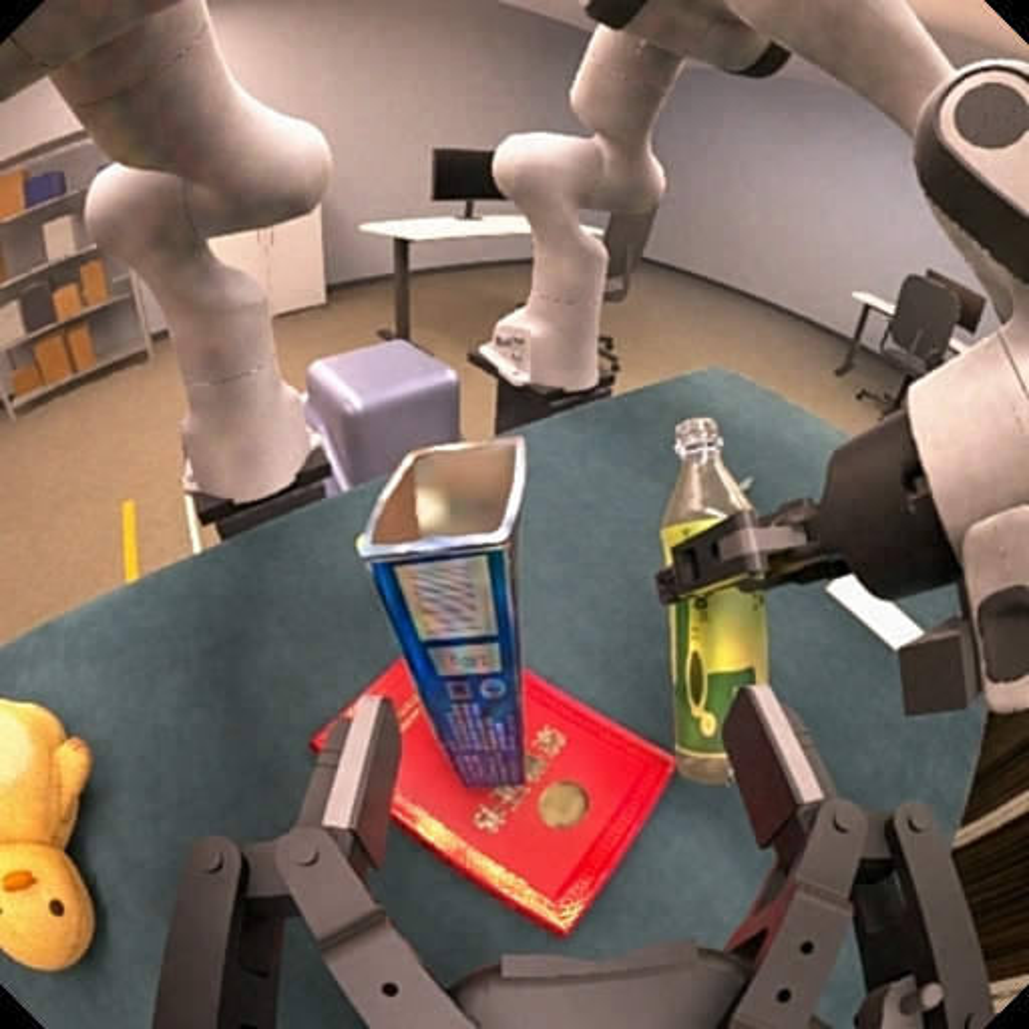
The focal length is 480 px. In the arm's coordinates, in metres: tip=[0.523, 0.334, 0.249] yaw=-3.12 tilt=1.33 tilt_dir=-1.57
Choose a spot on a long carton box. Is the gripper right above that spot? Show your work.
Long carton box: at (469, 688)
Going straight down, the gripper lands at: (510, 846)
Error right in the image ~ -0.027 m
Error up in the image ~ 0.041 m
Image right, in the arm's axes = (cos(yaw), sin(yaw)) = (cos(-3.12), sin(-3.12)) = (-1.000, -0.022)
Image up, in the arm's axes = (-sin(yaw), cos(yaw)) = (0.022, -1.000)
Move = error right * image right + error up * image up = -0.027 * (-1.000, -0.022) + 0.041 * (0.022, -1.000) = (0.028, -0.040) m
Target = tip + move = (0.523, 0.334) + (0.028, -0.040) = (0.551, 0.294) m
Distance to move = sqrt(0.028**2 + (-0.040)**2) = 0.049 m
Lined up (within 0.02 m)? 0.049 >= 0.02, so no
